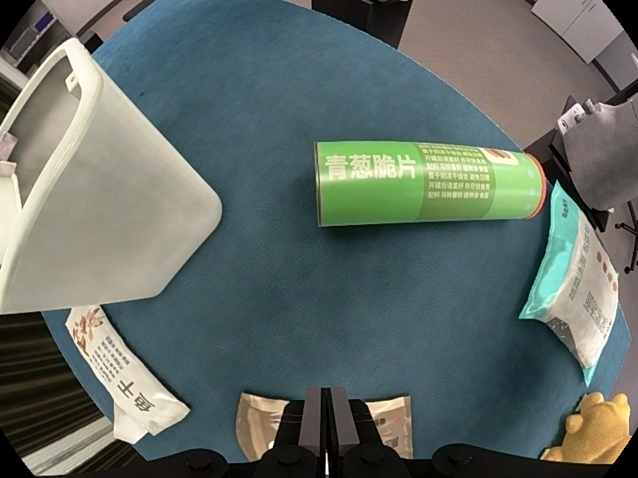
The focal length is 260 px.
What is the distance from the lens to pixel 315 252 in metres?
0.219

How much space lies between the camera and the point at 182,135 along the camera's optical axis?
238 millimetres

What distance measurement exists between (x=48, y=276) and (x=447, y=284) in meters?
0.291

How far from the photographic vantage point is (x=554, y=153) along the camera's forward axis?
0.238 meters

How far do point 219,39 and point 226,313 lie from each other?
0.356 metres

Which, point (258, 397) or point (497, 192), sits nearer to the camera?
point (497, 192)

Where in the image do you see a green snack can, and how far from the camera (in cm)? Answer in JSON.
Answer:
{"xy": [355, 177], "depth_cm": 16.2}

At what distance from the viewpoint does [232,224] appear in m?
0.223

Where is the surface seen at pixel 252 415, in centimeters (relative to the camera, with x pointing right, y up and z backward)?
(-5.8, -15.6, -18.3)

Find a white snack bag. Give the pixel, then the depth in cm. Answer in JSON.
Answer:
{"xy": [133, 402], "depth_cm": 17.6}

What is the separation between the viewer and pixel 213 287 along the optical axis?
21.5 cm

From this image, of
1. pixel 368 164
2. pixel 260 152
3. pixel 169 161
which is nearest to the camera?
pixel 169 161

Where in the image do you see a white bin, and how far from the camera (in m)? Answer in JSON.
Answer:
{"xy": [69, 145], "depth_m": 0.055}

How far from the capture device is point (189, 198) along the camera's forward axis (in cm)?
15.7

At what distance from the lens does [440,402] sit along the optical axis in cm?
19.7

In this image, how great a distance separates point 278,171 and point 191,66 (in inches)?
8.39

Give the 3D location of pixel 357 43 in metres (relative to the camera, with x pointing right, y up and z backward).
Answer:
(0.050, 0.251, -0.258)

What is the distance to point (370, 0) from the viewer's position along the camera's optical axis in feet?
0.913

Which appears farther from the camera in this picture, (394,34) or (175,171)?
(394,34)

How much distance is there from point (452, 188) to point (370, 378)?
0.566ft
